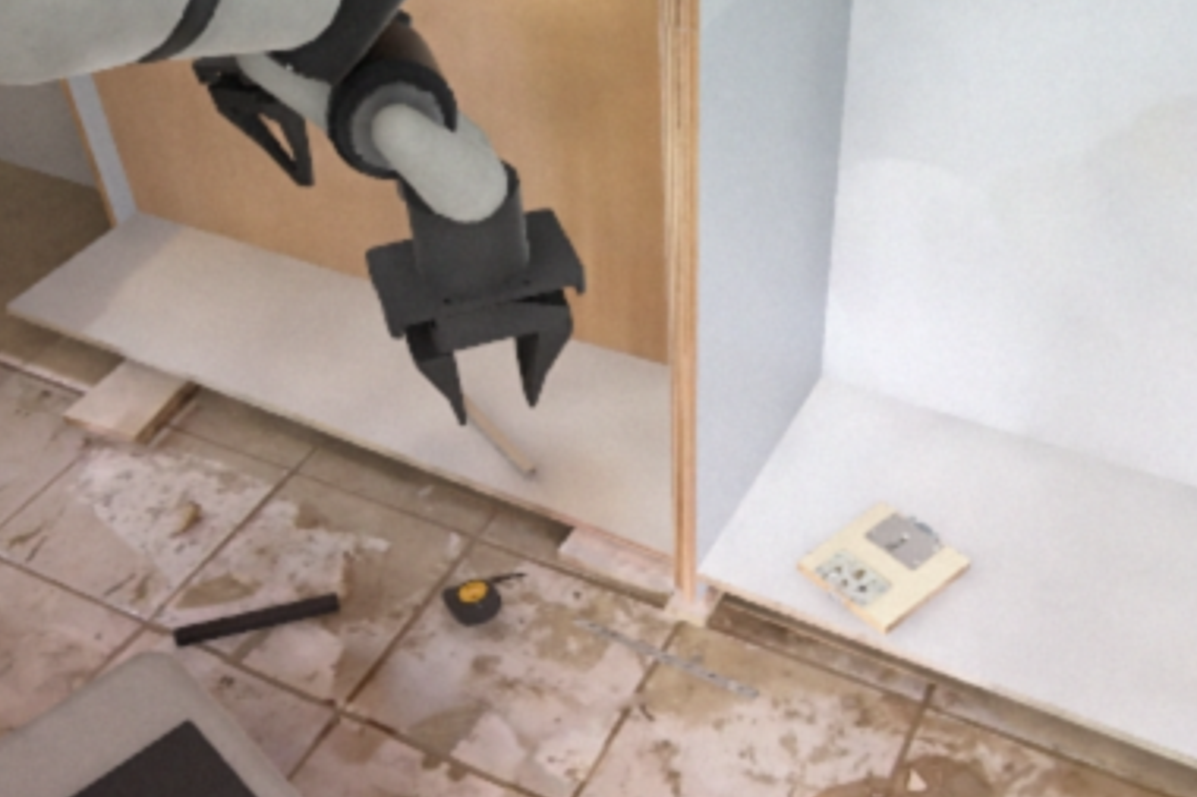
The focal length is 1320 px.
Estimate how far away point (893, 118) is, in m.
1.515
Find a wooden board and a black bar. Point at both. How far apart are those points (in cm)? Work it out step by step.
Wooden board: pixel (883, 565), depth ~ 153.9 cm
Black bar: pixel (272, 619), depth ~ 162.6 cm
Gap in the image plane ~ 73.9 cm
Depth gap = 162.6 - 153.9 = 8.7 cm
Distance = sqrt(gap in the image plane**2 + depth gap**2) = sqrt(73.9**2 + 8.7**2) = 74.4 cm
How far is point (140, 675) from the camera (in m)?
1.339
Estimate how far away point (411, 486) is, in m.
1.807
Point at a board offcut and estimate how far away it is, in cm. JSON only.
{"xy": [140, 398], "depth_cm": 194.4}
